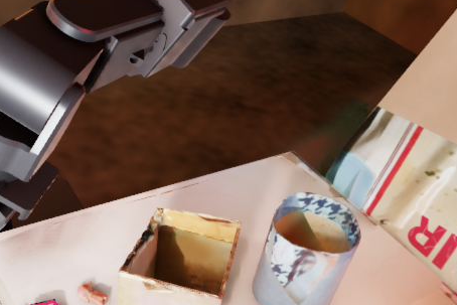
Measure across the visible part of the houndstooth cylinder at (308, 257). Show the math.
True size ~ 11.1 cm
Endpoints: (264, 242), (346, 270)
Size in pixels = sqrt((346 - 264)**2 + (270 - 242)**2) = 87 px
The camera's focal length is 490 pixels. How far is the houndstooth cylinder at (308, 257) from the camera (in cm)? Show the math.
Distance = focal length * true size / size in pixels = 490 * 11.1 / 87 = 62.5 cm
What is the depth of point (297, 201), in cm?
70.3
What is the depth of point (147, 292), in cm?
50.7
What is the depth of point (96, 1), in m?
0.407
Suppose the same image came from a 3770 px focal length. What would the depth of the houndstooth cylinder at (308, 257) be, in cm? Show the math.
Distance = focal length * true size / size in pixels = 3770 * 11.1 / 87 = 481.0 cm
